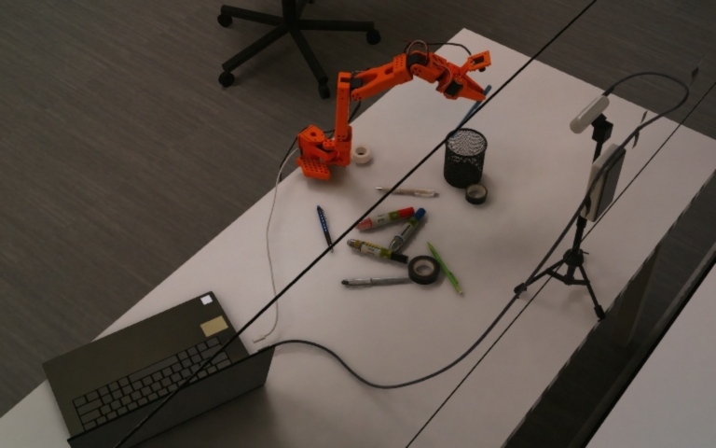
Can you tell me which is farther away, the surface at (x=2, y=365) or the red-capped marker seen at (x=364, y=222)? surface at (x=2, y=365)
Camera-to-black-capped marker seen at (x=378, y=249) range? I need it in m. 1.92
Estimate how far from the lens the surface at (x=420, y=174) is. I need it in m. 2.10
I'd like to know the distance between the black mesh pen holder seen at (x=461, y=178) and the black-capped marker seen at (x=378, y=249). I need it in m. 0.26
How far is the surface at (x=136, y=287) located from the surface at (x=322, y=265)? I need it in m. 1.08
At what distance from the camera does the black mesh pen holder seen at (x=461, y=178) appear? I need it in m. 2.04
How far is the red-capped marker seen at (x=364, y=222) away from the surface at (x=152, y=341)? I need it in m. 0.50
